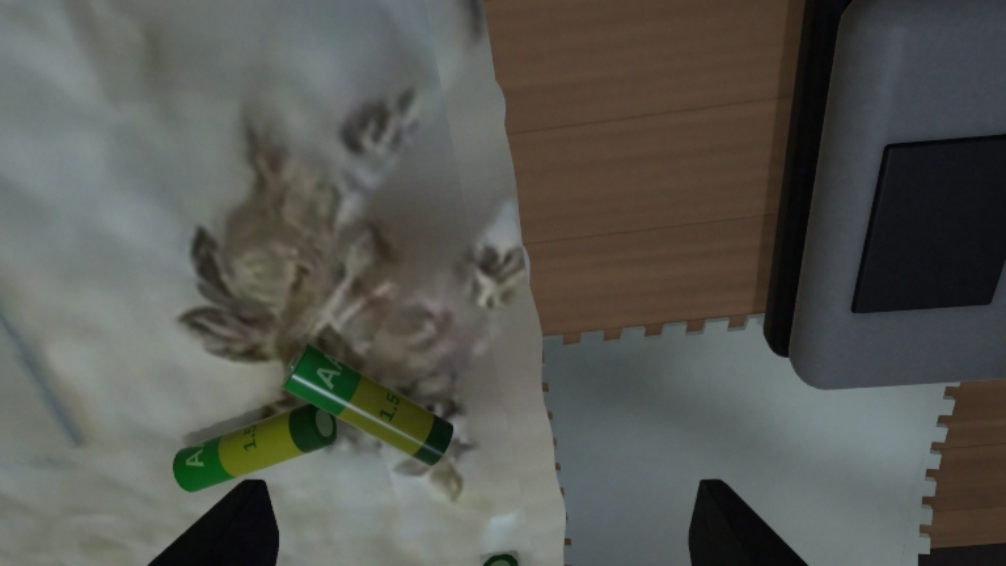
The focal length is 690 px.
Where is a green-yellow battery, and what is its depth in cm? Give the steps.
Location: (379, 421)
Opposite edges: (289, 362), (447, 446)
Apparent size = √((447 − 289)² + (446 − 362)²) = 179 px
Real size ≈ 5.1 cm
Depth = focal length × real size / apparent size = 690 × 5.1 / 179 = 19.7 cm
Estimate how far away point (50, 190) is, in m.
0.17
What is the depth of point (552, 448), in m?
0.22
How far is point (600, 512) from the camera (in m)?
1.23
